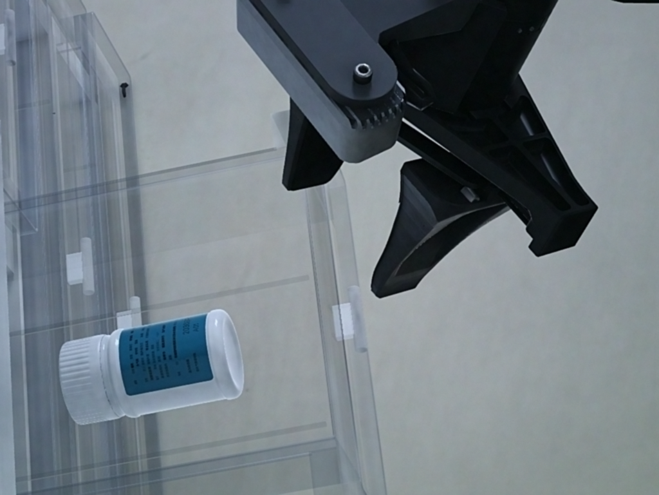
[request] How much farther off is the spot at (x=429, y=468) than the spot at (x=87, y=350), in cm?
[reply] 15.5
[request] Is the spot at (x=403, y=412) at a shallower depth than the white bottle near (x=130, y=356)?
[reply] No.
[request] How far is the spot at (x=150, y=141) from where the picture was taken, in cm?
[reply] 104.2
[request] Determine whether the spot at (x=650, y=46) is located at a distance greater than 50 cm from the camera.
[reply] Yes.
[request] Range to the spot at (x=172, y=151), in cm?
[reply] 103.6
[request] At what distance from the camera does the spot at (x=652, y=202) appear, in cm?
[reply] 96.4
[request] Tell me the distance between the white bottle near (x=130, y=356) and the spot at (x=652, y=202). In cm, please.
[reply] 32.5
